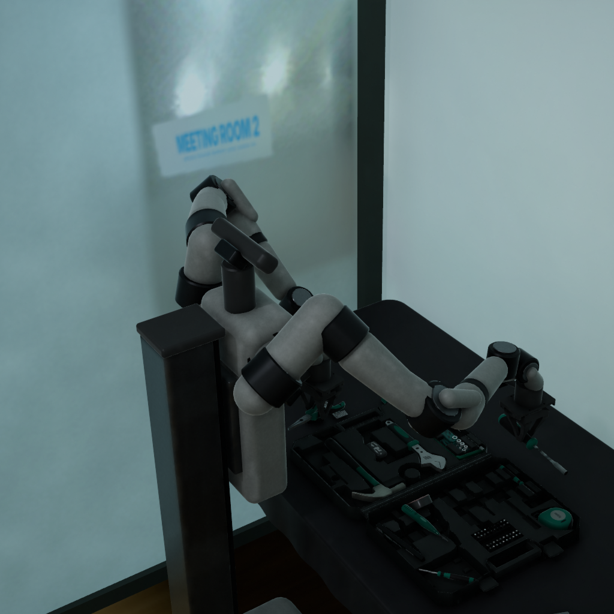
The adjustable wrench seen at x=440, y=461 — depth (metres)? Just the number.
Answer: 2.47
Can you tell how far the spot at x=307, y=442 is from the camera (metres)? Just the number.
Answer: 2.53
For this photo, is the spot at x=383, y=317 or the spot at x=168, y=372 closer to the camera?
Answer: spot at x=168, y=372
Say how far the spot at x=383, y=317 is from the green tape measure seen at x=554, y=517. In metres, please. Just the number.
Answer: 0.87
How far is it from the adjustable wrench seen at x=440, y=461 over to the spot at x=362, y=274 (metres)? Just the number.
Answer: 0.82
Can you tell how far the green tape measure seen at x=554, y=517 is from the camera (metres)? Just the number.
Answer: 2.30
